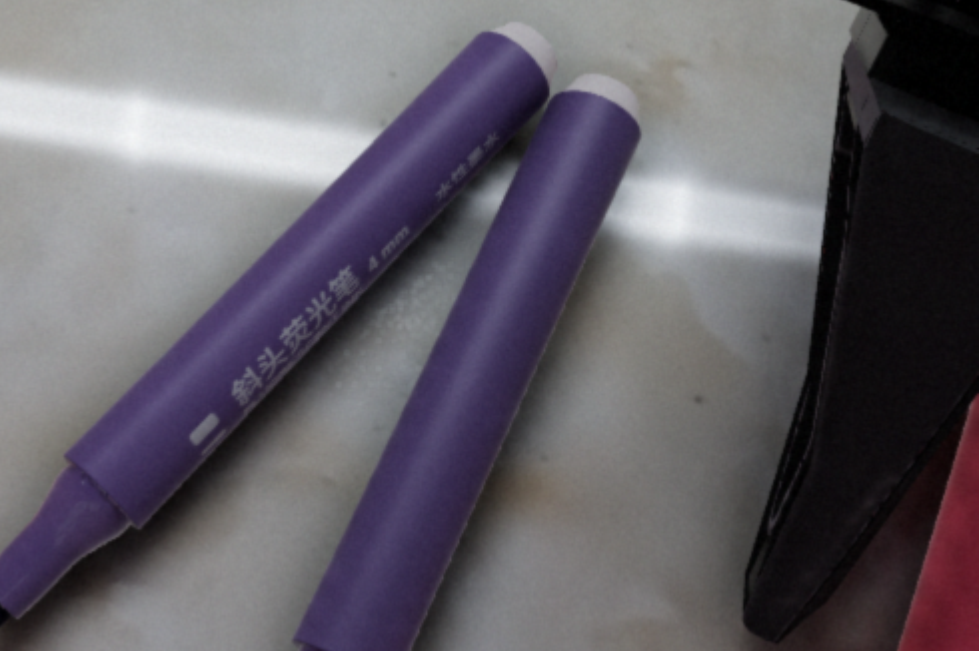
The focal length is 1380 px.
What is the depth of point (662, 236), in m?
0.220
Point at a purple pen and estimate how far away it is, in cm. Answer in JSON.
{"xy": [412, 516], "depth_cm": 18.4}
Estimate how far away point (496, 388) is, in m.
0.193
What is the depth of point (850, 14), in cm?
23.8
